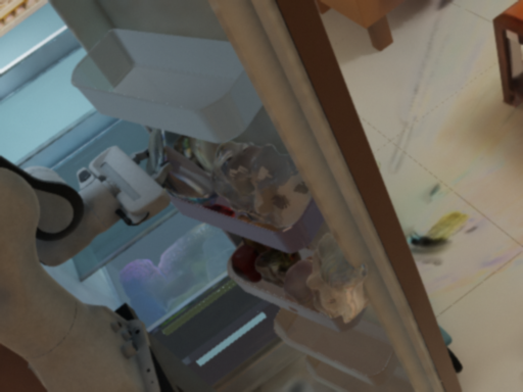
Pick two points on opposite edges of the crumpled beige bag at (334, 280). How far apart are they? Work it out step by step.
True span ~ 15.7 cm
Edges: (312, 260), (364, 307)
Apparent span = sqrt((364 - 312)**2 + (307 - 260)**2) = 70 px
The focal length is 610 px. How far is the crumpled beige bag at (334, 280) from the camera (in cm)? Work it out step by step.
Depth = focal length * true span / apparent span = 610 * 15.7 / 70 = 136.8 cm
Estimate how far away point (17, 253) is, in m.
0.77
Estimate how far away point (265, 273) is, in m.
1.53
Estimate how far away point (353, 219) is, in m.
1.20
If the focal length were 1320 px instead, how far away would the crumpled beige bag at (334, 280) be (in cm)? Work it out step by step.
Depth = focal length * true span / apparent span = 1320 * 15.7 / 70 = 296.1 cm
